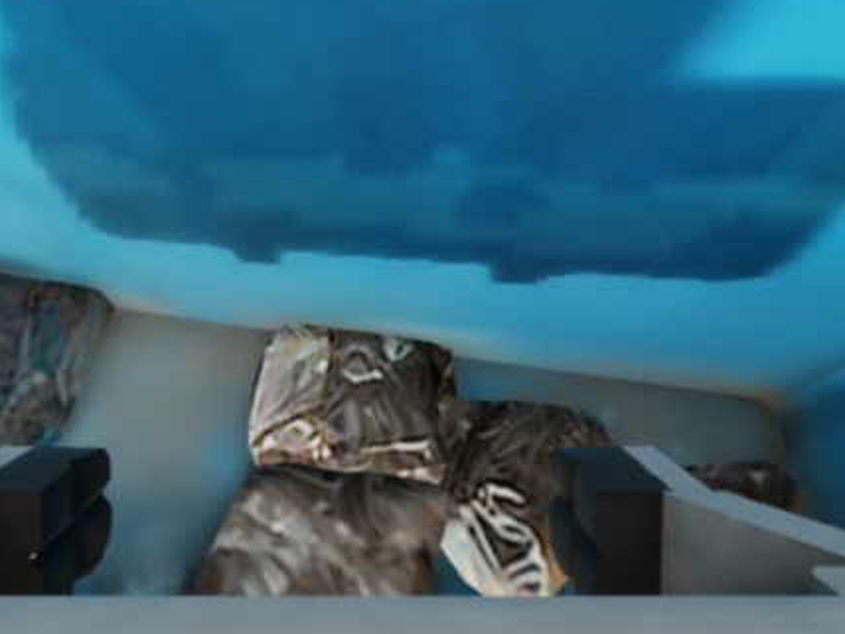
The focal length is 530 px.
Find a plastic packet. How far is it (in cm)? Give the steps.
Pixel: (385, 427)
Opposite edges: (253, 392), (440, 410)
Apparent span = sqrt((440 - 253)**2 + (410 - 392)**2) = 188 px
True span ~ 7.3 cm
Distance from the camera = focal length * true span / apparent span = 530 * 7.3 / 188 = 20.6 cm
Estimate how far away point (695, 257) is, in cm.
14.6
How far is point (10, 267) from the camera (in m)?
0.223
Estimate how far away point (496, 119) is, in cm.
11.7
